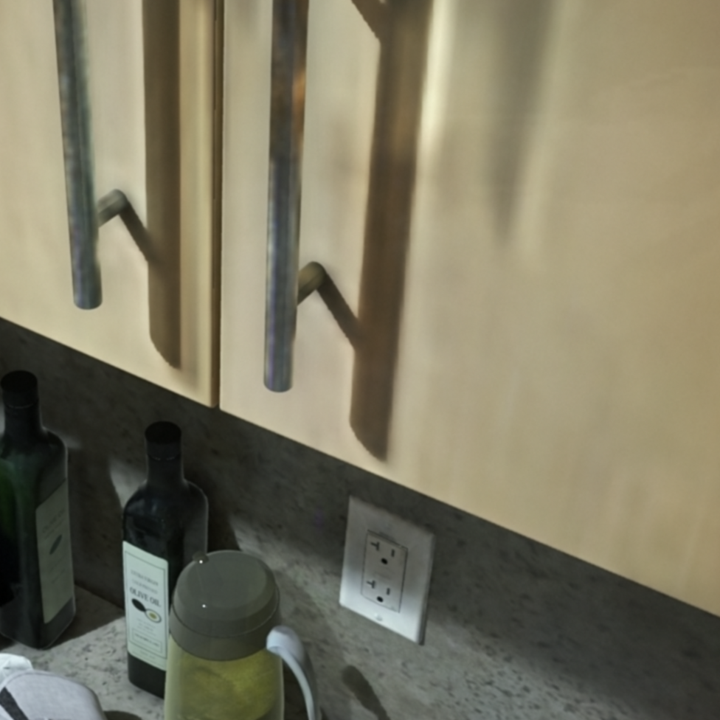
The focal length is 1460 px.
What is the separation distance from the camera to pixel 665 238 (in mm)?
472

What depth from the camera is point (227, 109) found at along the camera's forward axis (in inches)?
20.99

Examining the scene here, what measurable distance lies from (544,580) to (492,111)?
57.7 centimetres

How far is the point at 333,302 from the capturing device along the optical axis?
558mm

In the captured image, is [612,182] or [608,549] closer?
[612,182]

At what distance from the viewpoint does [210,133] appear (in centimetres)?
54.3

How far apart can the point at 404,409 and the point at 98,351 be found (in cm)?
15.4

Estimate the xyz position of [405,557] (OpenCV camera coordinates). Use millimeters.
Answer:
(33, 142, 1051)

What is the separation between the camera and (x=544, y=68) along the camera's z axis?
1.511 feet

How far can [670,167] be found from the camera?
45.7 cm

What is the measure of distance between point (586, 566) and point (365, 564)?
7.12 inches

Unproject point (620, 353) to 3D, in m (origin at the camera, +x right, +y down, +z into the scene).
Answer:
(0.090, -0.002, 0.504)

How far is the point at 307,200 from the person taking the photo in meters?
0.537

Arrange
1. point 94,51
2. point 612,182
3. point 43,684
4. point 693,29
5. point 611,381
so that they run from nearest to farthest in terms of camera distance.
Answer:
point 693,29
point 612,182
point 611,381
point 94,51
point 43,684

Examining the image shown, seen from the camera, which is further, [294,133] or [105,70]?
[105,70]

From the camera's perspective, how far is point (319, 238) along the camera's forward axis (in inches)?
21.42

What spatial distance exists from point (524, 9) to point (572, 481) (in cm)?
18.2
